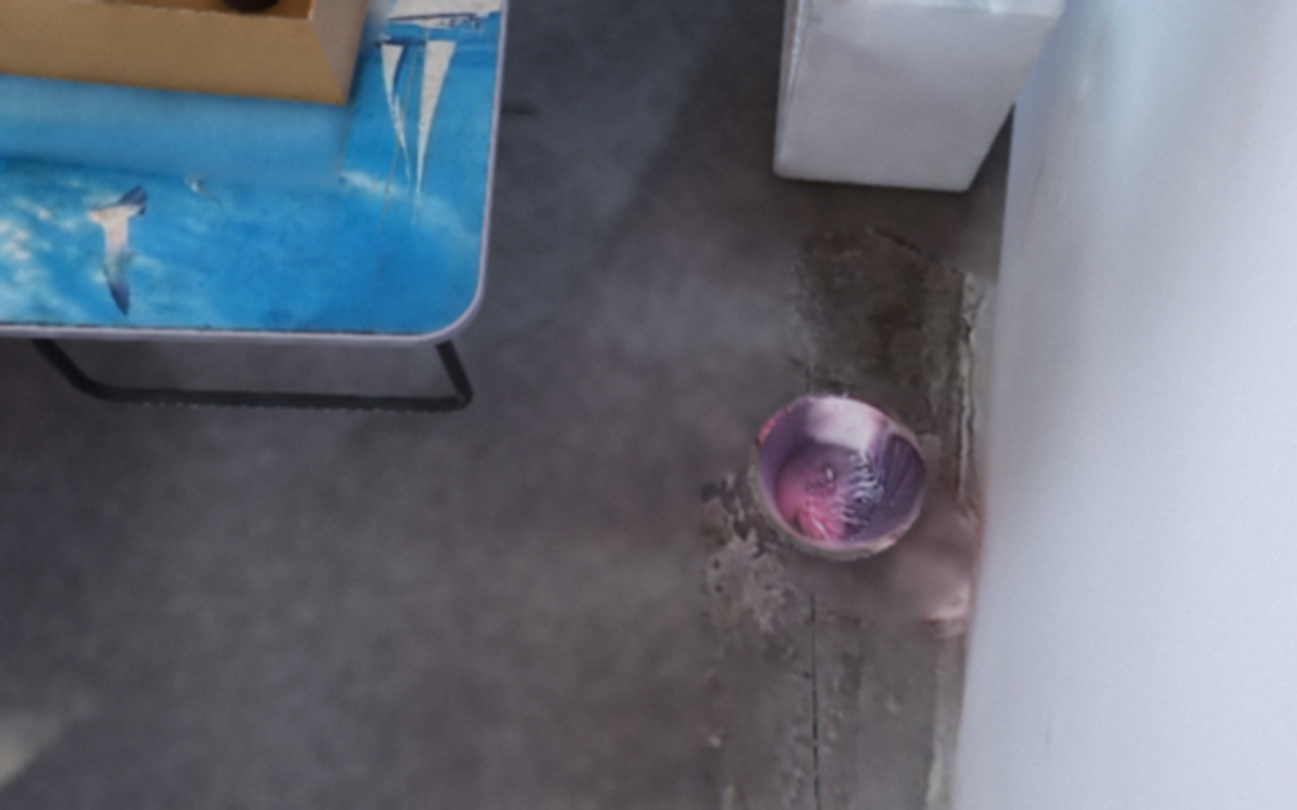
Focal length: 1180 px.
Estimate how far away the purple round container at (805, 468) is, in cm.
120.7
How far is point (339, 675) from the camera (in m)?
1.220
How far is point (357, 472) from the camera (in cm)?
129.0
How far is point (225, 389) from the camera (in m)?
1.319
